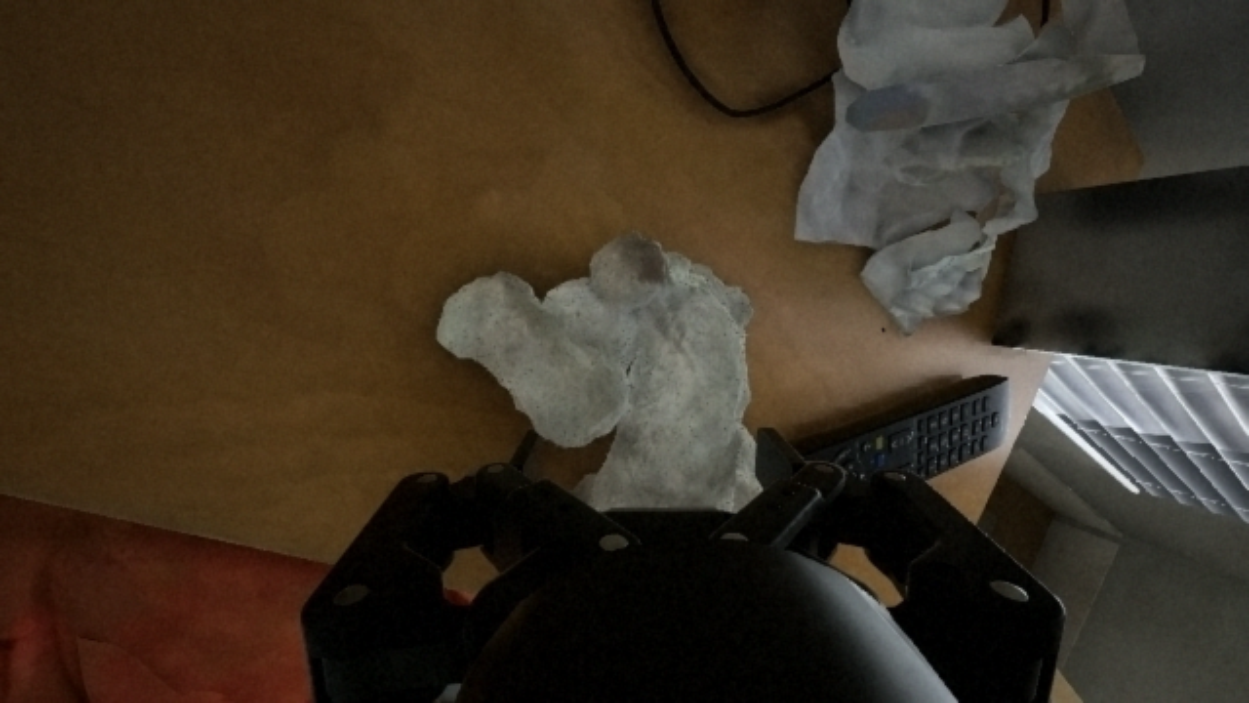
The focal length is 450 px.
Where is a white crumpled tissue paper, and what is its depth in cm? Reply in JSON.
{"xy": [929, 65], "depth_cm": 19.4}
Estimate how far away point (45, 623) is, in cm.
28.1
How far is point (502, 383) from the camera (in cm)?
16.7
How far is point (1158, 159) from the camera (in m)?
0.41
